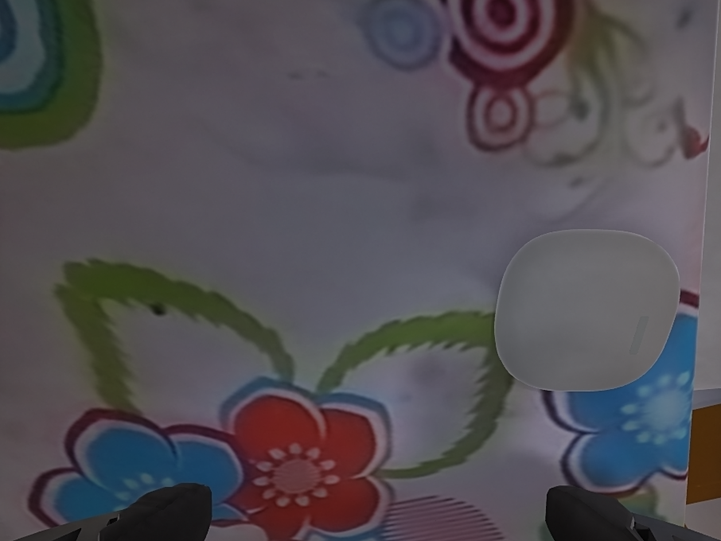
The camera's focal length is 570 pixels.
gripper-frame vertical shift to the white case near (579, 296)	4 cm up
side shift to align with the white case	5 cm right
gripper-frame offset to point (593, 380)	6 cm right; 2 cm up; 4 cm forward
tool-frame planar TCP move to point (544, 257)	4 cm right; 5 cm up
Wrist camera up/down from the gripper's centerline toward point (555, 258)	up
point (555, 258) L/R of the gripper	right
